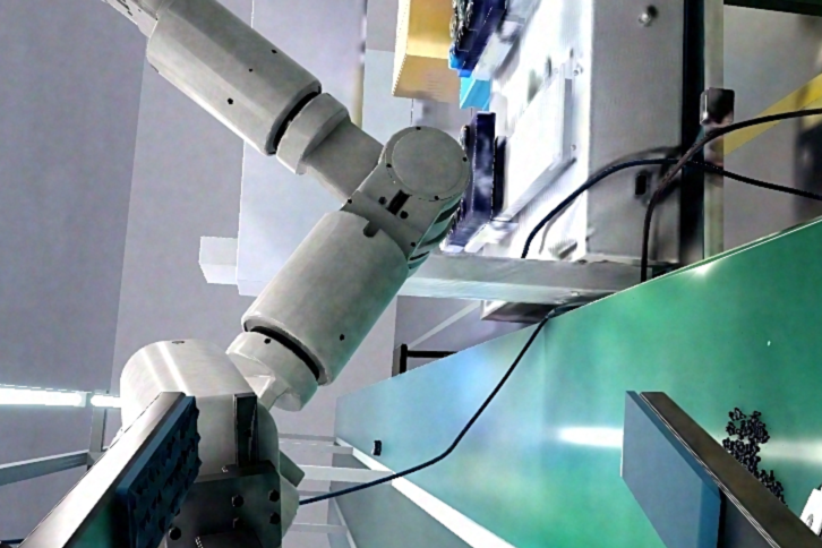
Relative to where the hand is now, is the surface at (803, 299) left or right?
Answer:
Going by the photo, right.
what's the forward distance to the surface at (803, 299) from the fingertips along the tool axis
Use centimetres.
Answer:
Estimated 34.6 cm.
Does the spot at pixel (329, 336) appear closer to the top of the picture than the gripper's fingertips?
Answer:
Yes.
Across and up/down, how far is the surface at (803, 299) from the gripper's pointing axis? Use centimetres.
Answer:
You'd move 24.7 cm right and 3.9 cm down.
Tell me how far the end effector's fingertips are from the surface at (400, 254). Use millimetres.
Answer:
The gap is 391 mm.
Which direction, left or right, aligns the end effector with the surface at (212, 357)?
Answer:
Left, I think.
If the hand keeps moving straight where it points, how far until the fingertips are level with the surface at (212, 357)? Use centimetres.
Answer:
15.0 cm along the approach axis.
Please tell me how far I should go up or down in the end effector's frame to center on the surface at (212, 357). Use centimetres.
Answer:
Move 2.3 cm down.
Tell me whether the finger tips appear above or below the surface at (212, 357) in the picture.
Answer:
In the picture, the finger tips are below the surface at (212, 357).
